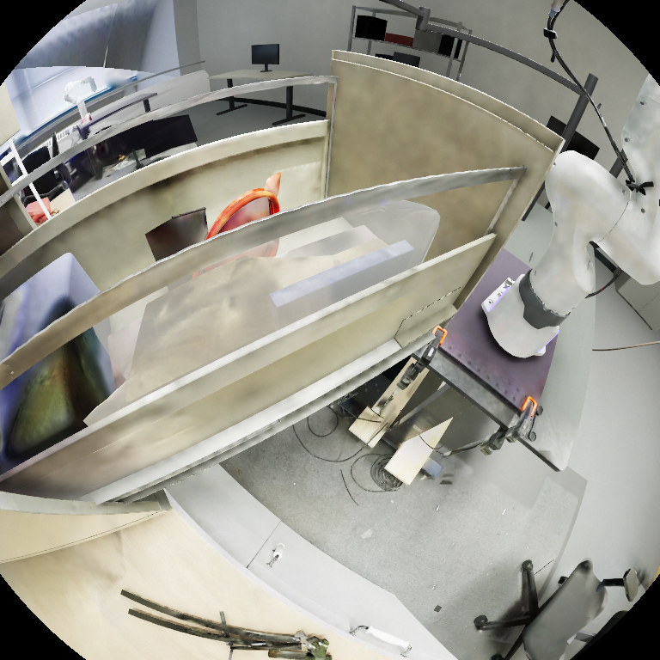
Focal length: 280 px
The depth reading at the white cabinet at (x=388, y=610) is 54.7 cm.
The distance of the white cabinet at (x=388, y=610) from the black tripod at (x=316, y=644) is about 55.7 cm.
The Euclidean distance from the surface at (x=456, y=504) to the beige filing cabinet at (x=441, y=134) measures 146.8 cm.
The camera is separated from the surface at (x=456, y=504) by 110.8 cm.
